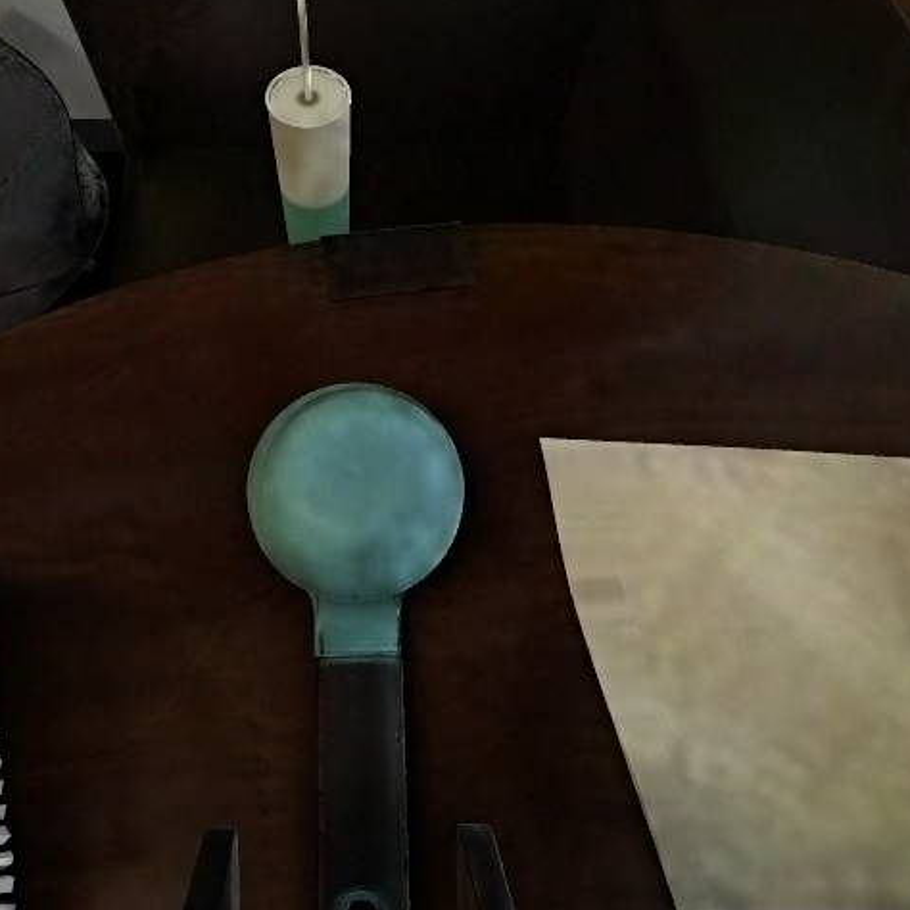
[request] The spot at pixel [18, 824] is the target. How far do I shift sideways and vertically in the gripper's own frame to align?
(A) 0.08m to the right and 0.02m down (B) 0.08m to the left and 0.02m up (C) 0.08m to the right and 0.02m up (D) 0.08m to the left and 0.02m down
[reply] D
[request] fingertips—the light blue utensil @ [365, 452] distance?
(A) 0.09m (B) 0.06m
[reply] A
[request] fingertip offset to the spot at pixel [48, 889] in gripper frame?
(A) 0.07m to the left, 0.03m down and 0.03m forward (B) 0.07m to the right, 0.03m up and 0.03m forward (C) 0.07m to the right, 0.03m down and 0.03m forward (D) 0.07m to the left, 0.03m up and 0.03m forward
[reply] A
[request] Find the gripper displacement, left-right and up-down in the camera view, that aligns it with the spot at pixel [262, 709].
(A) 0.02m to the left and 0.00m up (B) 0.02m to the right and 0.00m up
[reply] A
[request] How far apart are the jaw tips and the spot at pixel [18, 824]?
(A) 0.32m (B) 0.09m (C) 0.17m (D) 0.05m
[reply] B
